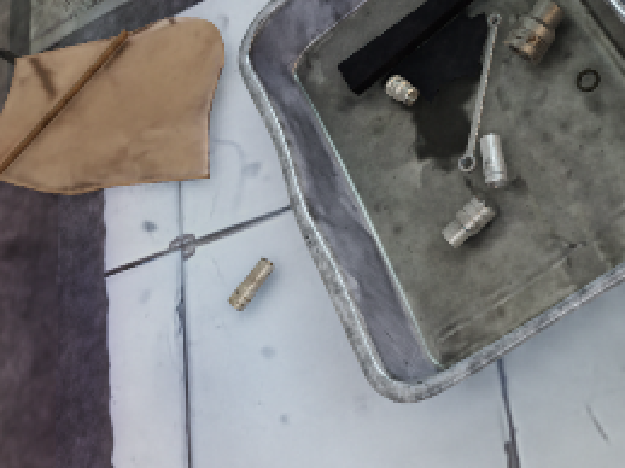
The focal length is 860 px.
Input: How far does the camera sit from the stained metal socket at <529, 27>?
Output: Close to 64.6 centimeters.
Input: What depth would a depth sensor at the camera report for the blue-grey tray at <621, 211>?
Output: Approximately 60.2 centimeters.
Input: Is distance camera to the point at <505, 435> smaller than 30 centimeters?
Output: No
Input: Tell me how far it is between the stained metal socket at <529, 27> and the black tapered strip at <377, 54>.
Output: About 14.4 centimeters, straight-line.
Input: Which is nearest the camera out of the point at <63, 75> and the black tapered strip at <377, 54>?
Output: The black tapered strip at <377, 54> is closer to the camera.
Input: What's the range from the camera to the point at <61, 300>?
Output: 92.3 centimeters from the camera.
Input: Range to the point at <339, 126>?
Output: Somewhere near 76.5 centimeters.
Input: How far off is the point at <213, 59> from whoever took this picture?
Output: Around 87.4 centimeters.
